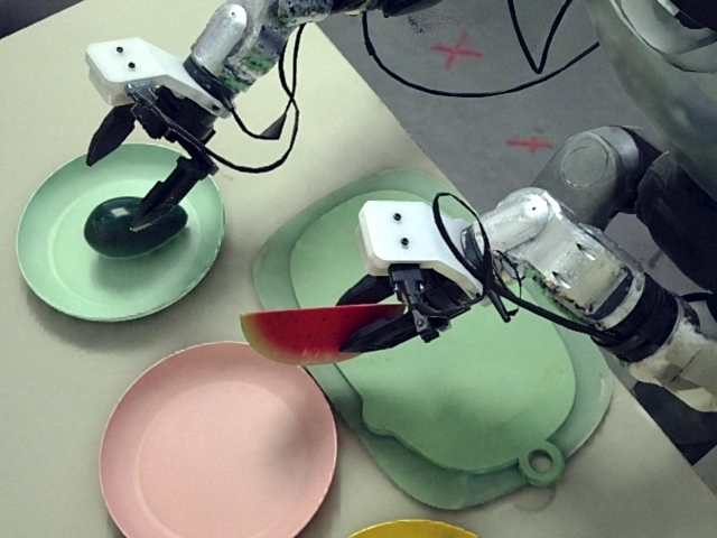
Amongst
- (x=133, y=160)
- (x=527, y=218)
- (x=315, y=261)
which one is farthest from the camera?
(x=133, y=160)

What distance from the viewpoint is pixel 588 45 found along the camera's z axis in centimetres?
205.1

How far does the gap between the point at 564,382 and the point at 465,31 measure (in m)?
1.371

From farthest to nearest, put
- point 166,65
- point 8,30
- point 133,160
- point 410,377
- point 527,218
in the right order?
point 8,30 > point 133,160 > point 410,377 > point 166,65 > point 527,218

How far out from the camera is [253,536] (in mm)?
795

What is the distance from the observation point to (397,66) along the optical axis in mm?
2047

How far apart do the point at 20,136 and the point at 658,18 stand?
631mm

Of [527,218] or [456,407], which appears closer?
[527,218]

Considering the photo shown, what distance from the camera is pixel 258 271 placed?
91.9 cm

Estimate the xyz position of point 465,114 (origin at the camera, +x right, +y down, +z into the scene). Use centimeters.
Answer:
(20.9, -30.1, 197.5)

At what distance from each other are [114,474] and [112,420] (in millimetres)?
44

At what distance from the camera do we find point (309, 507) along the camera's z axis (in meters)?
0.796

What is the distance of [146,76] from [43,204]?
0.245 meters

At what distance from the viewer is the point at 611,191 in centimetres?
108.2

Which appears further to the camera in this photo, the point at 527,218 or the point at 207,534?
the point at 207,534

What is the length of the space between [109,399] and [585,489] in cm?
40.5

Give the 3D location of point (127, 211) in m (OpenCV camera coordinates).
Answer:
(-0.204, -0.051, 0.891)

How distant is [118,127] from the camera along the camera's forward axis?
0.883m

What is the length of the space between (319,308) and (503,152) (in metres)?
1.223

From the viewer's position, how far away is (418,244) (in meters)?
0.684

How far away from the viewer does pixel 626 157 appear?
3.530 ft

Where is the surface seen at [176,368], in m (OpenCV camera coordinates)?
(-0.155, 0.084, 0.860)

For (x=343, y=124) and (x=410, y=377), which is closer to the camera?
(x=410, y=377)
